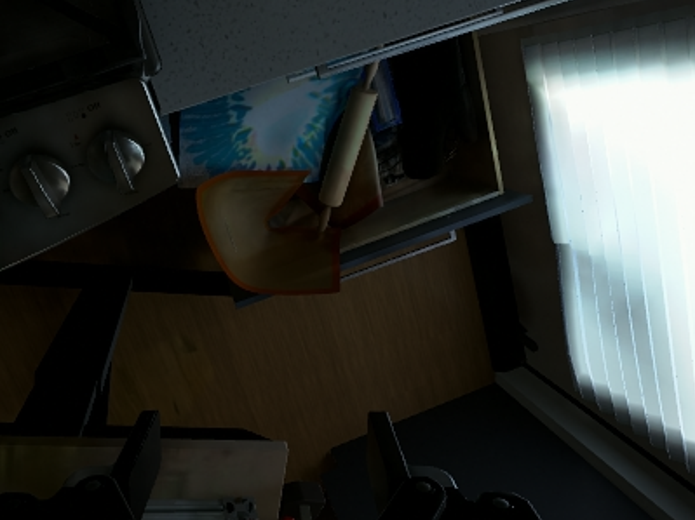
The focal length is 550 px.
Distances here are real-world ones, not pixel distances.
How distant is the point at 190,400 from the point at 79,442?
1003 millimetres

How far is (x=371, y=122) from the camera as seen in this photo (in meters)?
1.227

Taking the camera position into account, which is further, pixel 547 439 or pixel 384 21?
pixel 547 439

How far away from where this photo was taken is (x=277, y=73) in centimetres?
51.7

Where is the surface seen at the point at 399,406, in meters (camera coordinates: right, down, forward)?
(0.159, 0.459, 1.772)

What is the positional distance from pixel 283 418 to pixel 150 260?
629 millimetres

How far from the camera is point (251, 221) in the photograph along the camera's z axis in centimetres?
125.4

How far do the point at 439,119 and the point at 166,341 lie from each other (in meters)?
0.917

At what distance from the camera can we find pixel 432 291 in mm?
1693

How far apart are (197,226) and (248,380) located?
0.480 meters

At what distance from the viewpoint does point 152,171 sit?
50.1 cm

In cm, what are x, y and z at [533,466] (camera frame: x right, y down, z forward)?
(47.6, 53.6, 150.1)

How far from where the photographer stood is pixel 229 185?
1082 millimetres

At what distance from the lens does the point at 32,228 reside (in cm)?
48.6

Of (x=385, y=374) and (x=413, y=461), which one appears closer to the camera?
(x=413, y=461)

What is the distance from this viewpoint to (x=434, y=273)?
167.8 centimetres

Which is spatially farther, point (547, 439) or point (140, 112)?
point (547, 439)
